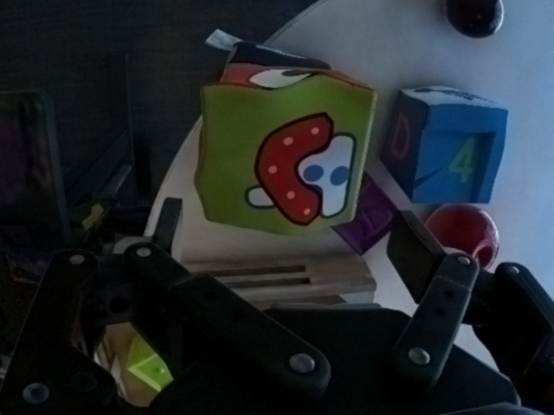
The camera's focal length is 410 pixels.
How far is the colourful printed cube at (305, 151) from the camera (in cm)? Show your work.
Physical span ≈ 8.4 cm
Edge pixels: (198, 144), (366, 156)
Apparent span = √((366 − 198)² + (156 − 144)²) = 168 px
Depth = focal length × physical span ÷ apparent span = 410 × 8.4 ÷ 168 = 20.5 cm
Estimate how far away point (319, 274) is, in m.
0.380
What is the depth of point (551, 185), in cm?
37.6
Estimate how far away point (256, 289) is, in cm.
36.6
